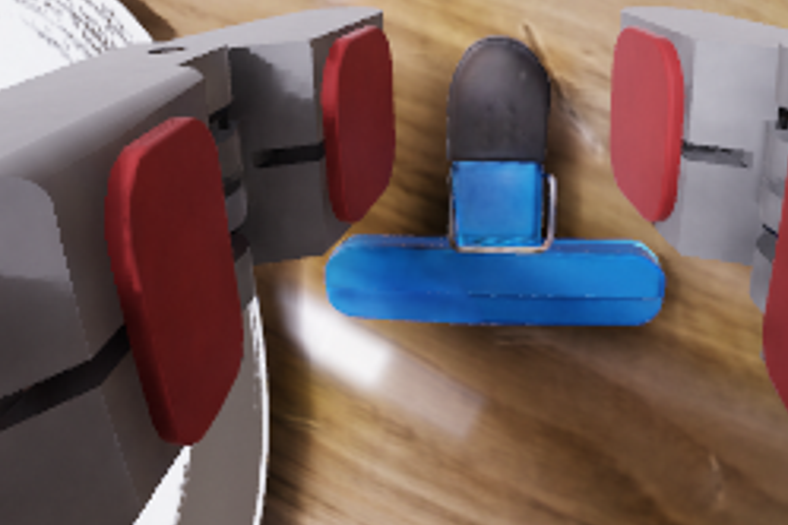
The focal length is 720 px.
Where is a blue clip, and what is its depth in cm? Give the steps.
Position in the image: (511, 251)
Edges: (495, 35), (495, 325)
Size in the image = 325 - 35 = 290 px
Real size: about 6.6 cm
Distance from the camera = focal length * real size / size in the image = 720 * 6.6 / 290 = 16.4 cm
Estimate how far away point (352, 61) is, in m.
0.112
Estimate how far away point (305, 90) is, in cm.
10.3
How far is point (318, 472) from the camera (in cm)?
16.7
